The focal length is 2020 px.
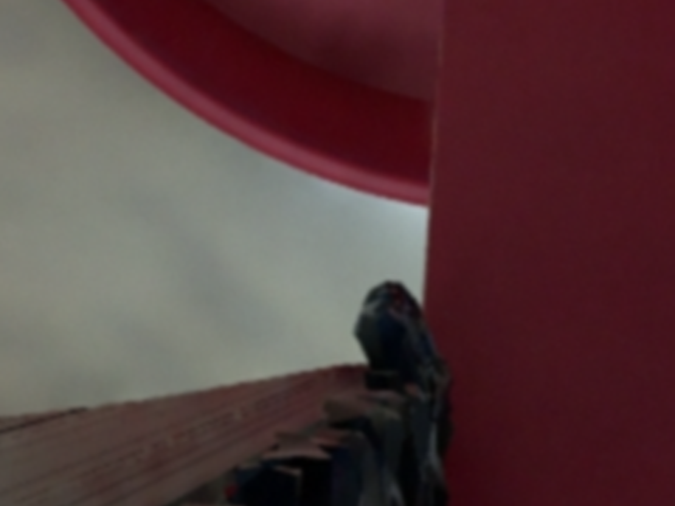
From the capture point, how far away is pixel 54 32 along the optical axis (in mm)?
198

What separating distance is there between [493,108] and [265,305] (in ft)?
0.333

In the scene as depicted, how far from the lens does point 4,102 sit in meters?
0.201

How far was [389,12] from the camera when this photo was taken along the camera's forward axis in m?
0.191

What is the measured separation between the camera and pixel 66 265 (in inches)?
8.15

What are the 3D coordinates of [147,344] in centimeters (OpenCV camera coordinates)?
(-1.9, 0.9, 21.0)

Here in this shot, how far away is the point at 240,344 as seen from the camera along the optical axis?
209mm

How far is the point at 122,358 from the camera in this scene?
210mm

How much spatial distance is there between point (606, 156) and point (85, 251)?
110mm

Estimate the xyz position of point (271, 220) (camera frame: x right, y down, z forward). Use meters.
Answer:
(-0.007, -0.003, 0.204)

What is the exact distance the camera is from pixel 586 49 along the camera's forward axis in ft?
0.370

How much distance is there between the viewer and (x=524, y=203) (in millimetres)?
101

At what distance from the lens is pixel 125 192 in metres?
0.204

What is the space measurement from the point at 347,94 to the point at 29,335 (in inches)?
1.77

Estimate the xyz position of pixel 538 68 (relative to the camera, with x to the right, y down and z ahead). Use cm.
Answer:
(1.1, -1.0, 11.1)
